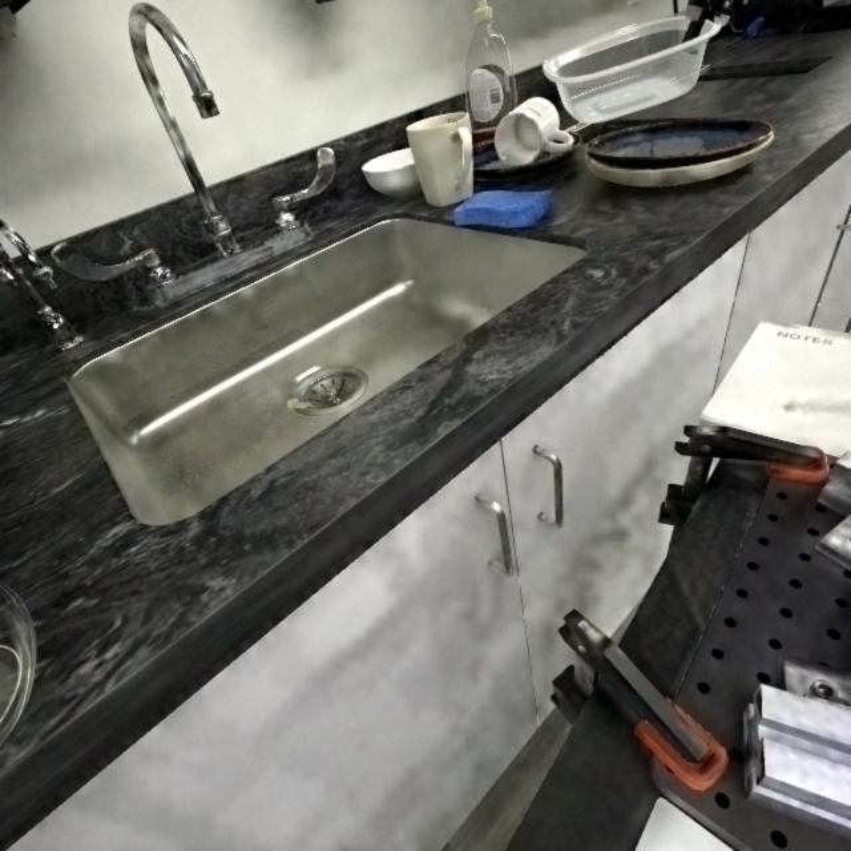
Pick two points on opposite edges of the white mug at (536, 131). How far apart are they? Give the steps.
Real size ~ 11.6 cm
Edge pixels: (497, 154), (559, 118)
Apparent size = sqrt((559 - 497)**2 + (154 - 118)**2) = 72 px
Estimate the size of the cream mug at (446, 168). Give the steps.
Real size ~ 13.5 cm
Edge pixels: (436, 115), (453, 203)
Apparent size = sqrt((453 - 436)**2 + (203 - 115)**2) = 90 px
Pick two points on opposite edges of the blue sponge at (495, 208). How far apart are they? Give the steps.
Real size ~ 12.5 cm
Edge pixels: (456, 208), (550, 208)
Apparent size = 550 - 456 = 94 px
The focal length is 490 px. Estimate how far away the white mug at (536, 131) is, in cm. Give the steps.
Depth = focal length * real size / apparent size = 490 * 11.6 / 72 = 78.9 cm
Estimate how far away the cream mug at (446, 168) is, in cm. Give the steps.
Depth = focal length * real size / apparent size = 490 * 13.5 / 90 = 73.5 cm
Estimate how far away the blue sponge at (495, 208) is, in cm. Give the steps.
Depth = focal length * real size / apparent size = 490 * 12.5 / 94 = 65.2 cm
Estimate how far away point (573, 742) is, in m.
0.302
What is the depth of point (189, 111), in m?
0.686
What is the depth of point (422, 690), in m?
0.504
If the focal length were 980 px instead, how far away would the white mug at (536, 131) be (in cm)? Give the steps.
Depth = focal length * real size / apparent size = 980 * 11.6 / 72 = 157.9 cm
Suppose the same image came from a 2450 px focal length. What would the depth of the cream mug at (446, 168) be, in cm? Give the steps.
Depth = focal length * real size / apparent size = 2450 * 13.5 / 90 = 367.5 cm
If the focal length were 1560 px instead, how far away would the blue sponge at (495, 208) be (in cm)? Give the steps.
Depth = focal length * real size / apparent size = 1560 * 12.5 / 94 = 207.4 cm
